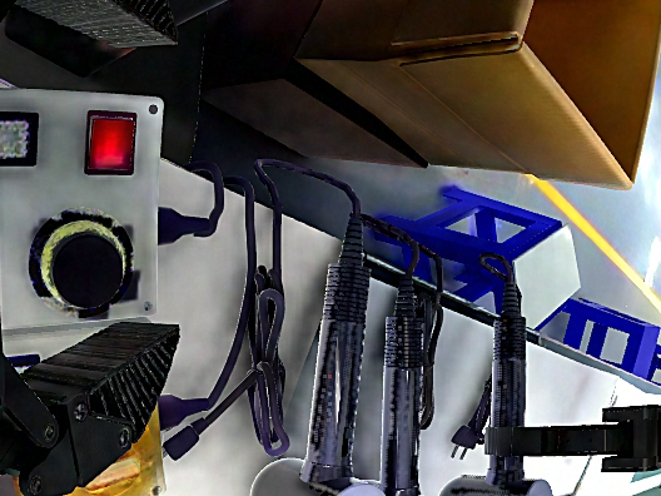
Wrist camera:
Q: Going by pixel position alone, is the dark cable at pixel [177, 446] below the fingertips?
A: Yes
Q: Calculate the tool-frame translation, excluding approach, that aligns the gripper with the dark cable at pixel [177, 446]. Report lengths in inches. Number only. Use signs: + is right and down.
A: (-2.2, 6.6)
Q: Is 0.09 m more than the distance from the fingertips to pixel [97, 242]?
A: Yes
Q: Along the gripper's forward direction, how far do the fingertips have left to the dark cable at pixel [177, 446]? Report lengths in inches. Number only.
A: 4.0
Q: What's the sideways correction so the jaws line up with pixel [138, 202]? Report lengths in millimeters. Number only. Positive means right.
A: -37
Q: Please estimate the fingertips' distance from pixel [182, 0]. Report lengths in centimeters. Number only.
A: 17.5
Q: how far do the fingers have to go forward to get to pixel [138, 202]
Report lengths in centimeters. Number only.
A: 4.5
